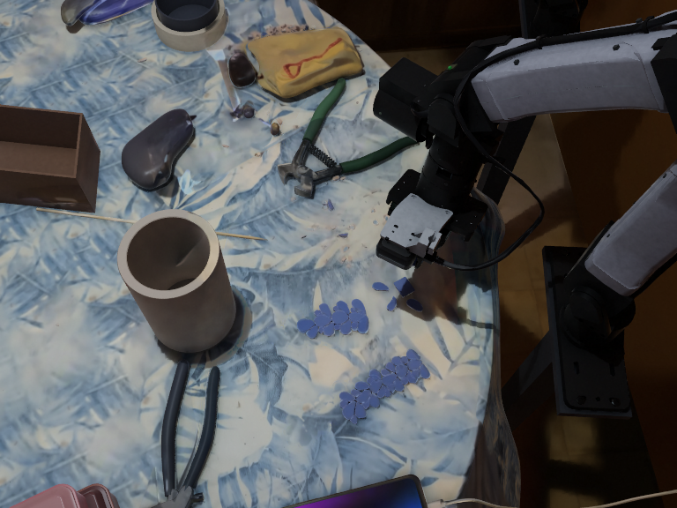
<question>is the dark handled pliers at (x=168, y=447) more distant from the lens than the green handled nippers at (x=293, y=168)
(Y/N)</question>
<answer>N</answer>
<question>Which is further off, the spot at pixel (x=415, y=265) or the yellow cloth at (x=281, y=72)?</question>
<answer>yellow cloth at (x=281, y=72)</answer>
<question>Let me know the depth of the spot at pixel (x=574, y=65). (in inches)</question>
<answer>20.9</answer>
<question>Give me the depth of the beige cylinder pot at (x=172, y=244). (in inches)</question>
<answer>30.3</answer>
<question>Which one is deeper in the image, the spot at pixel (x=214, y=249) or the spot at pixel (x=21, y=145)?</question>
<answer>spot at pixel (x=21, y=145)</answer>
